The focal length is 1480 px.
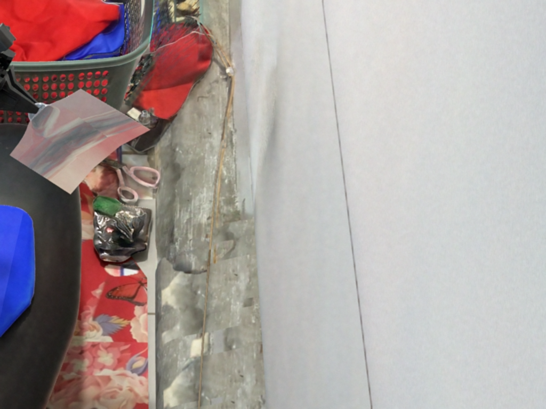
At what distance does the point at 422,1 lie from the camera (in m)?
1.477

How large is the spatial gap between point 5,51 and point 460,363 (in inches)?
48.38

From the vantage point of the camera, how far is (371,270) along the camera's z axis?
5.559ft

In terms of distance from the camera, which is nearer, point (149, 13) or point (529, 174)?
point (529, 174)

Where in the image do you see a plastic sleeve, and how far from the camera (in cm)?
(86, 124), 236.4 cm

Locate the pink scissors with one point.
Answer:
[105,162]

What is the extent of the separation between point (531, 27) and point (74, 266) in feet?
5.150

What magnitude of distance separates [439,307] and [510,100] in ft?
0.911

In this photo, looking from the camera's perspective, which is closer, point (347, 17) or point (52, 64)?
point (347, 17)

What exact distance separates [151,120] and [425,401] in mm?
1732

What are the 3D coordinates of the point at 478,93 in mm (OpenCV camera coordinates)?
(175, -94, 1260)

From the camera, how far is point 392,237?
62.60 inches

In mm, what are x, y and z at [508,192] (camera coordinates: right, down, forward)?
(185, -9, 1164)

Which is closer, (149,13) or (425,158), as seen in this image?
(425,158)

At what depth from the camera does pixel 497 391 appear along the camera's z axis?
1179mm

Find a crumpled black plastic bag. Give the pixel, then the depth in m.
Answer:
(118, 236), 2.896 m

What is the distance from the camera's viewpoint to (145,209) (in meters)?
2.949

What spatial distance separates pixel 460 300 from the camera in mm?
1301

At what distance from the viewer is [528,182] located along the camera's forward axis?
111.2 centimetres

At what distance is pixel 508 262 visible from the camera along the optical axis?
3.803ft

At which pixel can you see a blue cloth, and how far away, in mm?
(108, 43), 3051 mm
